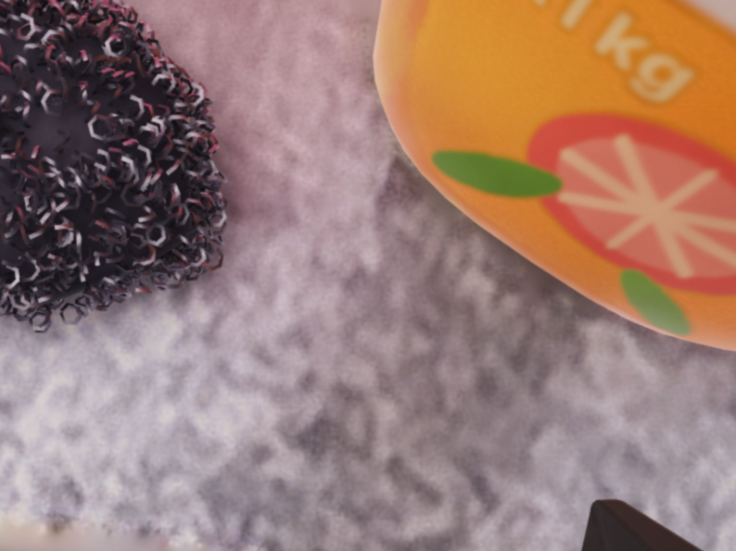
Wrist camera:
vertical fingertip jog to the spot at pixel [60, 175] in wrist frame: 0.019 m up
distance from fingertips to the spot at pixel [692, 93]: 0.073 m
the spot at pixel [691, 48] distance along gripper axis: 0.022 m
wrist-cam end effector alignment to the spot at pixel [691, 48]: 0.050 m right / 0.049 m up
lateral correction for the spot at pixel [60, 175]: 0.029 m left
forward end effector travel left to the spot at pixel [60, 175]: 0.064 m
